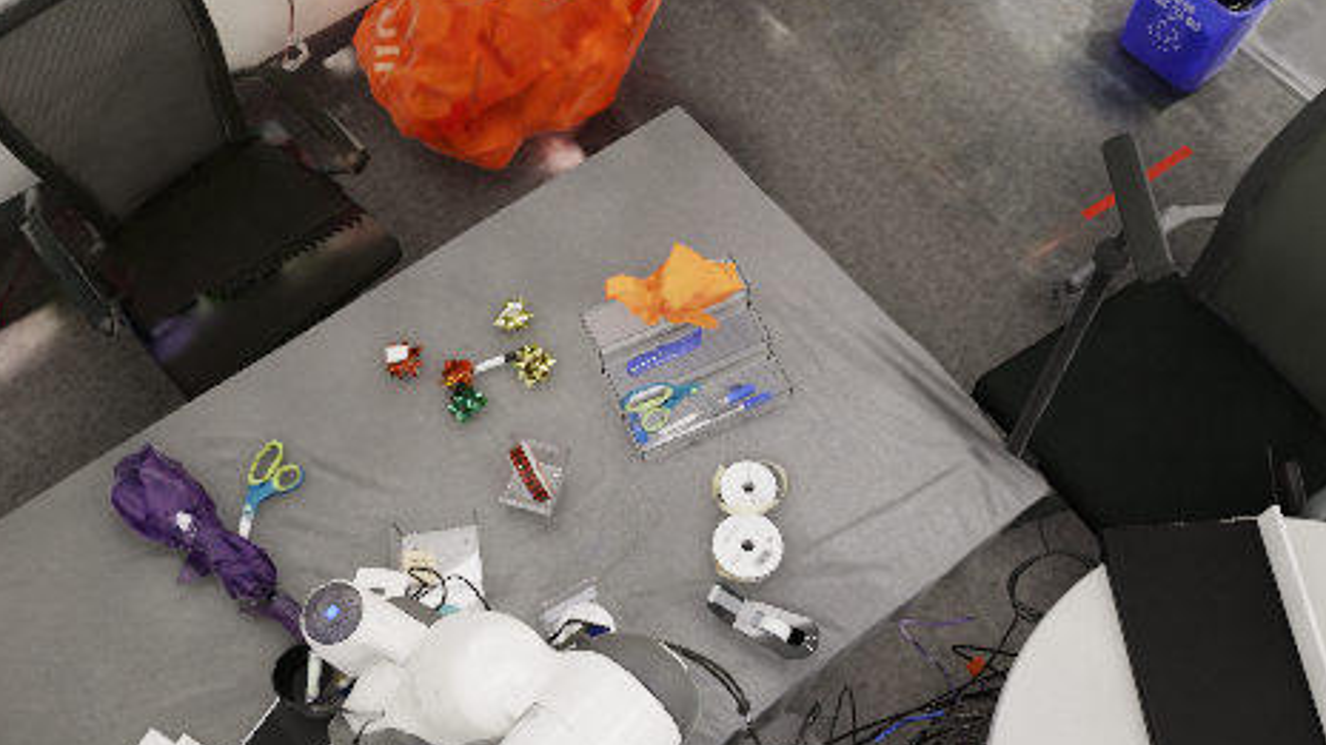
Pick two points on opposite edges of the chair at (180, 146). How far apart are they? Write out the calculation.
True size ≈ 57.3 cm
Edges: (37, 252), (284, 70)
Size in pixels = √((284 - 37)² + (252 - 70)²) = 307 px
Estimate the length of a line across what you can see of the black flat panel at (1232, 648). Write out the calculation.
True size ≈ 24.7 cm
Edges: (1132, 675), (1317, 627)
Size in pixels = √((1317 - 1132)² + (675 - 627)²) = 191 px
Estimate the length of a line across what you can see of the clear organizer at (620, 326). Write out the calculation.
True size ≈ 26.5 cm
Edges: (607, 389), (764, 322)
Size in pixels = √((764 - 607)² + (389 - 322)²) = 171 px
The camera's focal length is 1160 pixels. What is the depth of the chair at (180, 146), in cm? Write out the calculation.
Depth = focal length × true size / size in pixels = 1160 × 57.3 / 307 = 216.5 cm
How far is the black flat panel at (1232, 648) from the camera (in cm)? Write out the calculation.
Depth = focal length × true size / size in pixels = 1160 × 24.7 / 191 = 150.0 cm
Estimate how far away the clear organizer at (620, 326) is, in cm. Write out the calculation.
Depth = focal length × true size / size in pixels = 1160 × 26.5 / 171 = 179.8 cm
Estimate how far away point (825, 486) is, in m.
1.732
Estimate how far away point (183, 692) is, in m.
1.643
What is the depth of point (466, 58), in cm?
264.5
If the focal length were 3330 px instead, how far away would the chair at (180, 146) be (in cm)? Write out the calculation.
Depth = focal length × true size / size in pixels = 3330 × 57.3 / 307 = 621.5 cm
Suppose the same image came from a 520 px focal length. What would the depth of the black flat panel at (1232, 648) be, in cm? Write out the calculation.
Depth = focal length × true size / size in pixels = 520 × 24.7 / 191 = 67.2 cm
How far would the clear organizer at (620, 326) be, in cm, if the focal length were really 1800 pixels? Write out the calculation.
Depth = focal length × true size / size in pixels = 1800 × 26.5 / 171 = 278.9 cm
